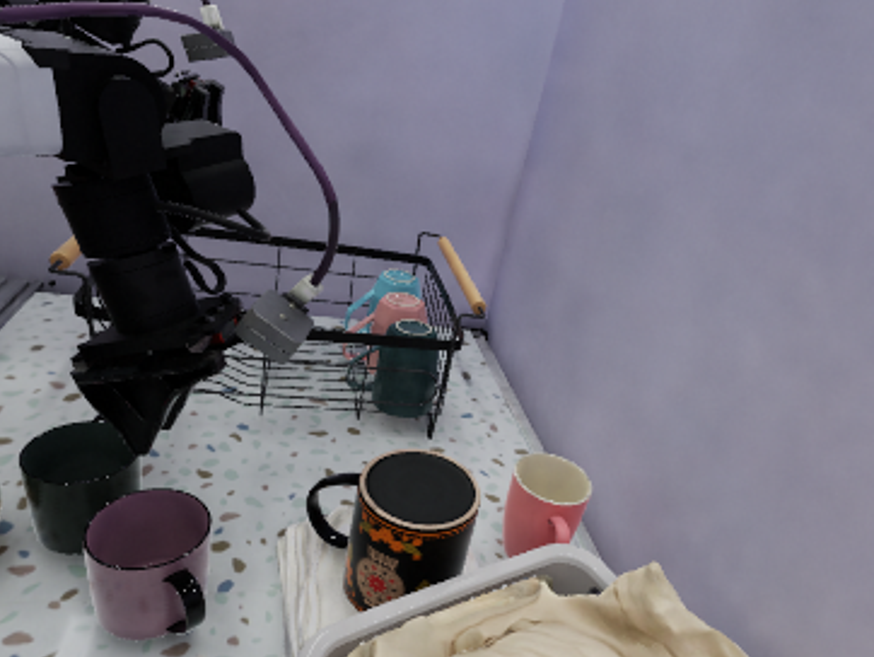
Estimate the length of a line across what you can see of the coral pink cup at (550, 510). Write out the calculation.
Real size ≈ 7.6 cm
Opposite edges: (507, 500), (581, 518)
Size in the image = √((581 − 507)² + (518 − 500)²) = 76 px
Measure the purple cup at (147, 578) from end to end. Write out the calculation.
Real size ≈ 11.8 cm
Opposite edges: (147, 488), (147, 639)
Size in the image = 639 − 488 = 151 px
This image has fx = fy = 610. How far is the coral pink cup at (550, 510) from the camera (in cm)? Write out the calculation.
Depth = focal length × real size ÷ size in the image = 610 × 7.6 ÷ 76 = 61.0 cm
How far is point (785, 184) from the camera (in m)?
0.48
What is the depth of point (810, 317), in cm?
45.2
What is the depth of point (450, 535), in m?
0.47
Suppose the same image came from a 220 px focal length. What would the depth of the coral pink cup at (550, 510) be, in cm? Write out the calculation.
Depth = focal length × real size ÷ size in the image = 220 × 7.6 ÷ 76 = 22.0 cm
